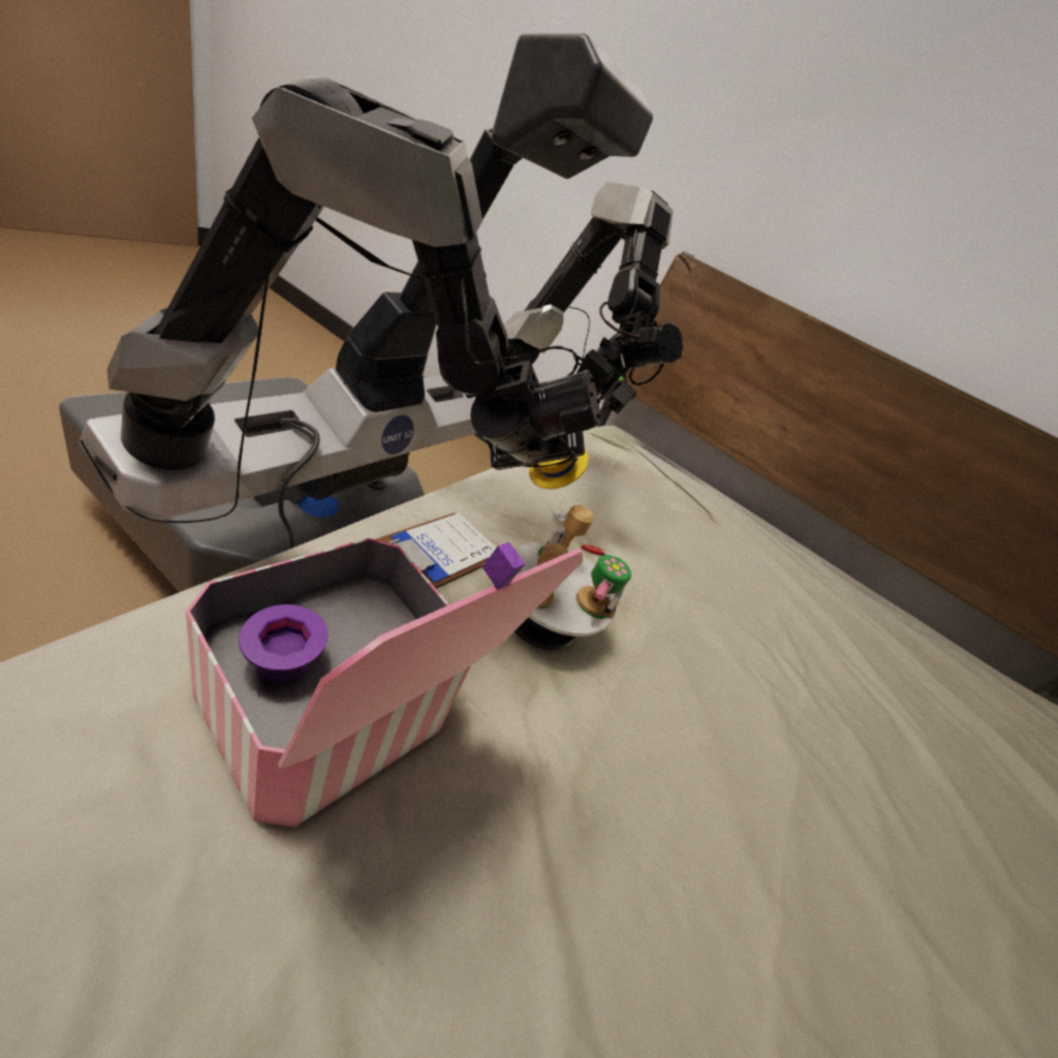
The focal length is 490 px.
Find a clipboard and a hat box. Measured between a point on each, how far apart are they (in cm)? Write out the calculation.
Clipboard: at (414, 550), depth ~ 76.3 cm
Hat box: at (277, 745), depth ~ 43.3 cm
Offset across the image ~ 16.5 cm
Depth offset = 76.3 - 43.3 = 33.0 cm
Straight-line distance = sqrt(offset across the image**2 + depth offset**2) = sqrt(16.5**2 + 33.0**2) = 36.9 cm
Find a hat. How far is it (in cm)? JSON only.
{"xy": [298, 635], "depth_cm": 49.2}
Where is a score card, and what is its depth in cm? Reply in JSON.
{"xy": [446, 547], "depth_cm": 80.7}
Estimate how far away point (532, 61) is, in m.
0.47
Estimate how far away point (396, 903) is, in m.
0.44
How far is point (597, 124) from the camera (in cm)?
48.6
